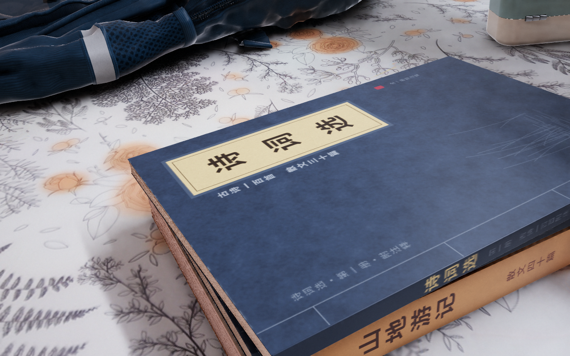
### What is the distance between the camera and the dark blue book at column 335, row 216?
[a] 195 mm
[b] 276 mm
[a] 195 mm

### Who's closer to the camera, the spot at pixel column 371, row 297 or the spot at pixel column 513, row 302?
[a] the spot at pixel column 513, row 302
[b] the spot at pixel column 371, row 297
[b] the spot at pixel column 371, row 297

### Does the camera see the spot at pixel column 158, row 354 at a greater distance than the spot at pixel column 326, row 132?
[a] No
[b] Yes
[a] No

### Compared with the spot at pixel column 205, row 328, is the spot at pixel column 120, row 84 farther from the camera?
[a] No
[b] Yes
[b] Yes

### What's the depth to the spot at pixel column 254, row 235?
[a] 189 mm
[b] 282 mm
[a] 189 mm

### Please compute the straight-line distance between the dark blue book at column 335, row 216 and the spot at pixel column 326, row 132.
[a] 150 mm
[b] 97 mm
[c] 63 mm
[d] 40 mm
[c] 63 mm

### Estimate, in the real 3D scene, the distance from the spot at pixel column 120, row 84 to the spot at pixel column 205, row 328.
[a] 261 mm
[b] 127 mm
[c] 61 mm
[a] 261 mm

